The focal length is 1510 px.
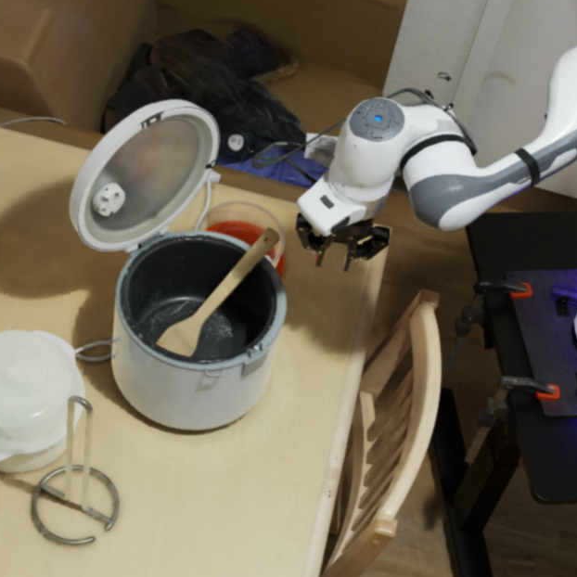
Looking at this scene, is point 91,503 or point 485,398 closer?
point 91,503

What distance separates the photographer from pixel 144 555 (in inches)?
89.56

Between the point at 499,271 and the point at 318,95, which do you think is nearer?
the point at 499,271

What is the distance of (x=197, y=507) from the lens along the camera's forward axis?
2333 millimetres

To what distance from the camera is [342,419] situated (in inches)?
97.01

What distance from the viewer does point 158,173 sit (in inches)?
89.44

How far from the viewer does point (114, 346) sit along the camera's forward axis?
236.1 cm

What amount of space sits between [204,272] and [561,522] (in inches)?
49.90

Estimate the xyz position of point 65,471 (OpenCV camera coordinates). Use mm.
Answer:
(-344, 283, 2329)

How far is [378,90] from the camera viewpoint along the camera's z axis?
3.385m

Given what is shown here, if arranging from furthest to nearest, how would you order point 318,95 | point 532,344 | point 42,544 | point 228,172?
point 318,95, point 228,172, point 532,344, point 42,544

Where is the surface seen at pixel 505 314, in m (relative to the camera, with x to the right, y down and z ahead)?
(0.385, 0.045, 2.685)

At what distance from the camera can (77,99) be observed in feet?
9.540

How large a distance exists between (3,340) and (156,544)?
1.268 feet

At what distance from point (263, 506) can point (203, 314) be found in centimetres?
31.2

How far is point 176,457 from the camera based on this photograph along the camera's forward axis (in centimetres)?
237.8

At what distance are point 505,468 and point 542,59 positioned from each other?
1059 millimetres

